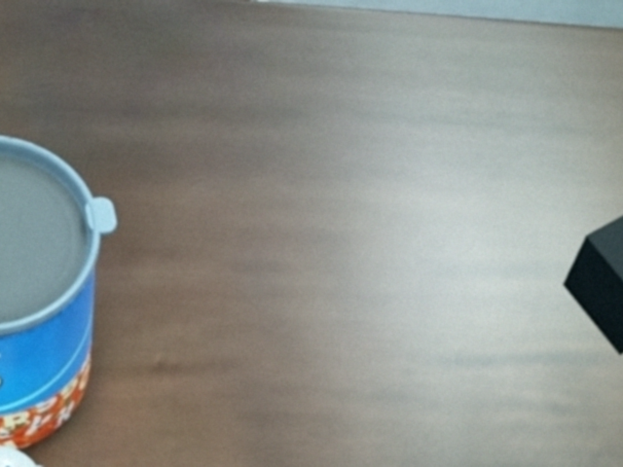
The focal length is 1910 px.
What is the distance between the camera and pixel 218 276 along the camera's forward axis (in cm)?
65.6

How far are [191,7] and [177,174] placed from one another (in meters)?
0.076

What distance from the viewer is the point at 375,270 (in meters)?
0.665

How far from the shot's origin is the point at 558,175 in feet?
2.283

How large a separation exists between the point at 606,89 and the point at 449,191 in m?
0.080

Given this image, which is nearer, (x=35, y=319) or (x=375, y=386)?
(x=35, y=319)

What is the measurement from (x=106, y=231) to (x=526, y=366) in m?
0.167

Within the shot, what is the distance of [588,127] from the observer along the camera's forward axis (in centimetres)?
70.9

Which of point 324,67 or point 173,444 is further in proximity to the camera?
point 324,67

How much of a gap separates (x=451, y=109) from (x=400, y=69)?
0.025 m

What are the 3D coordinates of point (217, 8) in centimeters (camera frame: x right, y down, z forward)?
(-3.5, -8.5, 71.7)

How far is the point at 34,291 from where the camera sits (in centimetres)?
55.4

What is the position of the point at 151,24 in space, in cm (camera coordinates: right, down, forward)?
(-5.9, -7.8, 71.0)

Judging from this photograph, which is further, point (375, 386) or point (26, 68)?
point (26, 68)

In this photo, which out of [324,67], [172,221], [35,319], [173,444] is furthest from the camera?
[324,67]

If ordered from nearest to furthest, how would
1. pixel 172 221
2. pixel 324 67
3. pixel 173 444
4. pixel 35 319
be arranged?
pixel 35 319 → pixel 173 444 → pixel 172 221 → pixel 324 67

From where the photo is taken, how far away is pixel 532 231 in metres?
0.682

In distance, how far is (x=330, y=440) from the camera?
0.628 metres

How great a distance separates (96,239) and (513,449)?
166 millimetres

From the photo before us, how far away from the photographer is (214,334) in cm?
64.4

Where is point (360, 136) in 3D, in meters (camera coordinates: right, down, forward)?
(0.018, -0.035, 0.694)

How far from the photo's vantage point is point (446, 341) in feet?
2.143
